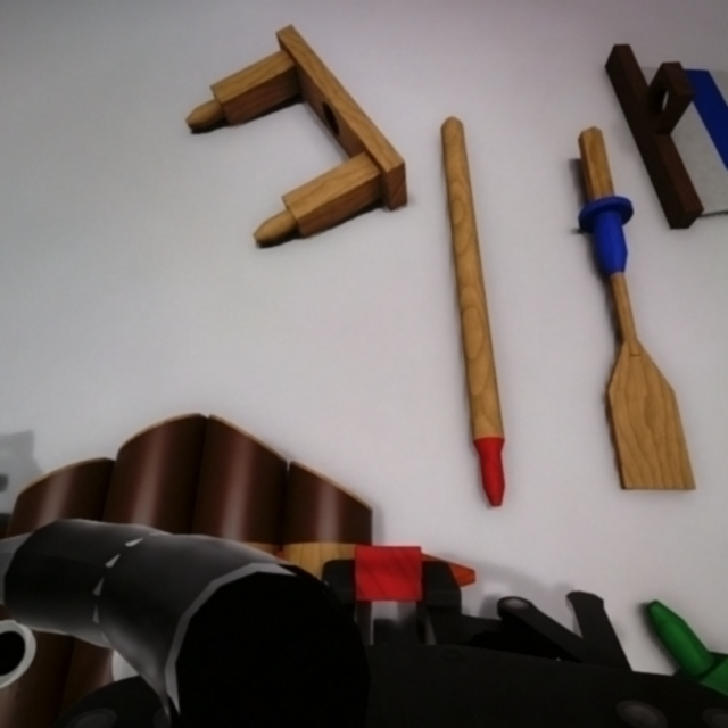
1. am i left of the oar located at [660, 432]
Yes.
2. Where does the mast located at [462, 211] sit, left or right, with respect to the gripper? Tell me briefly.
Going by the photo, right.
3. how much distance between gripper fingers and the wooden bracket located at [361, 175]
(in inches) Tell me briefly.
7.0 inches, roughly.
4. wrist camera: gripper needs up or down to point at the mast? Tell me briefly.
I'd say up.
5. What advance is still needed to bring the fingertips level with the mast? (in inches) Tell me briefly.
3.9 inches ahead.
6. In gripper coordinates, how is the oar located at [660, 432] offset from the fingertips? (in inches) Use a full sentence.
Shift 4.3 inches to the right, 1.3 inches up and 2.4 inches forward.
